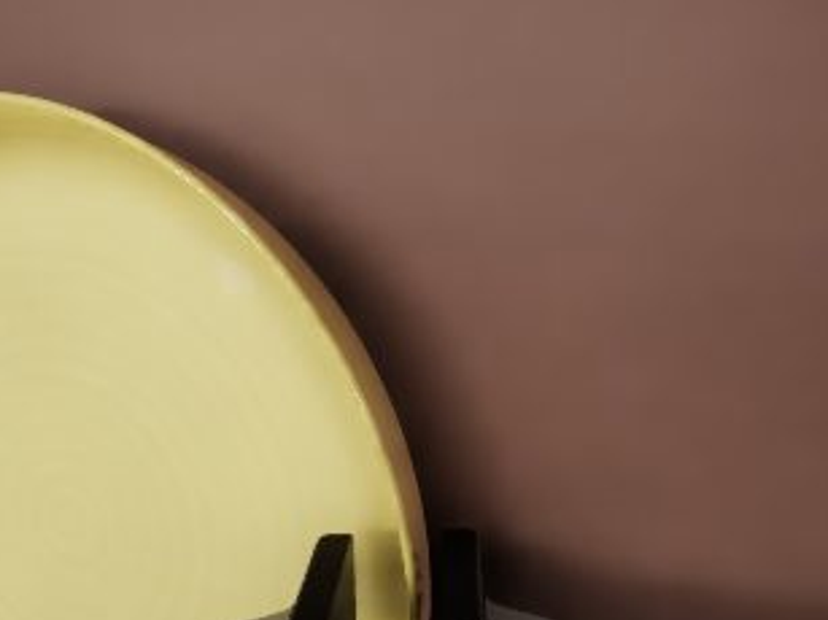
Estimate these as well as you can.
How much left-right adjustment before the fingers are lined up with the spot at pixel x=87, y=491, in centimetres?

left: 7.0 centimetres

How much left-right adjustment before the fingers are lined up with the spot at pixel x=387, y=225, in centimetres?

left: 0.2 centimetres

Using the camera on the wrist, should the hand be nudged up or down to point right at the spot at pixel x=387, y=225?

up

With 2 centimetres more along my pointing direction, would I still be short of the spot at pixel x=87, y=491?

yes

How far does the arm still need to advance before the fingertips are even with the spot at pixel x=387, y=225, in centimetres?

0.9 centimetres

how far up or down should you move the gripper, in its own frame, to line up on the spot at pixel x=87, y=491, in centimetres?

up: 0.5 centimetres

